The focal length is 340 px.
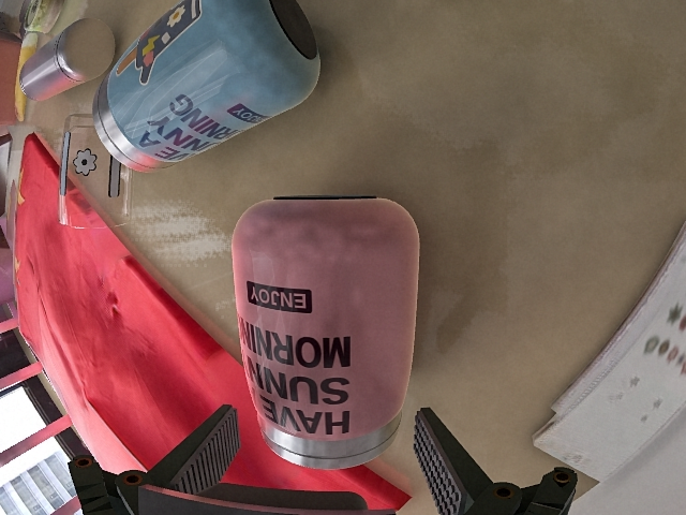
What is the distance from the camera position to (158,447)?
0.26m

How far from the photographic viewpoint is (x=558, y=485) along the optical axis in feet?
0.22

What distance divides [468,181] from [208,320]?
20.8 centimetres

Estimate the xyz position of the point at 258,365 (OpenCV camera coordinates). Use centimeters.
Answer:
(-3.4, 4.4, 12.9)

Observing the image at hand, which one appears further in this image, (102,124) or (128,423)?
(128,423)

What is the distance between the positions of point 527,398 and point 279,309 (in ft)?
0.53

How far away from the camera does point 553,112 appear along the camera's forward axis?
0.456ft

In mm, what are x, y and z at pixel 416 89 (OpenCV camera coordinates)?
(39, -89, 162)

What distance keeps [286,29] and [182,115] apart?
62 mm

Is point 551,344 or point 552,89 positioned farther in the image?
point 551,344

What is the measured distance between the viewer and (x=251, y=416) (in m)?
0.22

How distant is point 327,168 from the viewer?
188mm

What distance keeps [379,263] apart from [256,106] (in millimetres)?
91

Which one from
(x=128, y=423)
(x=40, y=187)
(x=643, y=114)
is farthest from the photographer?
(x=40, y=187)

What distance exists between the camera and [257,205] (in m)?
0.13

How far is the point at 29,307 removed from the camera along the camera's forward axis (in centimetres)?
38.9

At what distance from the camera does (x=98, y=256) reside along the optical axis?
0.26m
